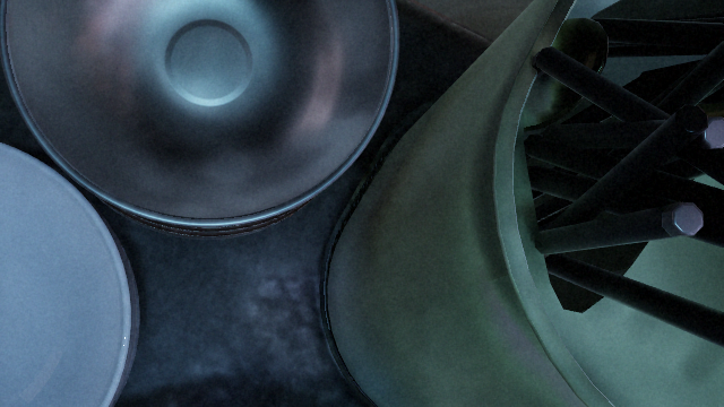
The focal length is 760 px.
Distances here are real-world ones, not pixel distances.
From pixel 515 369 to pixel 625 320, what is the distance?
32 mm

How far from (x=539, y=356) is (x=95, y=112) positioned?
0.737 feet

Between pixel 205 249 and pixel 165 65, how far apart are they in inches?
4.08

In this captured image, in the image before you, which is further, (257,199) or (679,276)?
(257,199)

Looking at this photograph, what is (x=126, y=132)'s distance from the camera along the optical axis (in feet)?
1.09

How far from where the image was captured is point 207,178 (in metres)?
0.34

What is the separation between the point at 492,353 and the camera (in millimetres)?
212

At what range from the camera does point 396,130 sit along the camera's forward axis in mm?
422

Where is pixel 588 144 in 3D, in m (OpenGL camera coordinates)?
(0.054, 0.014, -0.179)

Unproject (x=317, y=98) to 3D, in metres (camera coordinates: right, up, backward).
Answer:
(-0.021, 0.048, -0.348)

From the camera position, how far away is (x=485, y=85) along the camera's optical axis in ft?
0.79

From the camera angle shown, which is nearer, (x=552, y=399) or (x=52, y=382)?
(x=552, y=399)

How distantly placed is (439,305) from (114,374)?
0.13m

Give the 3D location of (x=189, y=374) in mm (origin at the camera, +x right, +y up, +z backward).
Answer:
(-88, -87, -384)

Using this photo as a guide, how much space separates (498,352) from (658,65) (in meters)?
0.19

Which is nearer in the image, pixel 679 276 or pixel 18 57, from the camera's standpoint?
pixel 679 276

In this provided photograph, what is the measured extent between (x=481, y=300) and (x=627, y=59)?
0.19 m

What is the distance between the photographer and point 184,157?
0.34 metres

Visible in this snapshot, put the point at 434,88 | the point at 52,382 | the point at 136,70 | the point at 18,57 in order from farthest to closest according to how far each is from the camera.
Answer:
the point at 434,88 → the point at 136,70 → the point at 52,382 → the point at 18,57

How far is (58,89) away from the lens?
0.31 m

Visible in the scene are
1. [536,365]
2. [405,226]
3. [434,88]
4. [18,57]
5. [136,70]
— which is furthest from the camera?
[434,88]

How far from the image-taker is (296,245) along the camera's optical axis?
412 millimetres

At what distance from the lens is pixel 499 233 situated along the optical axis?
187mm
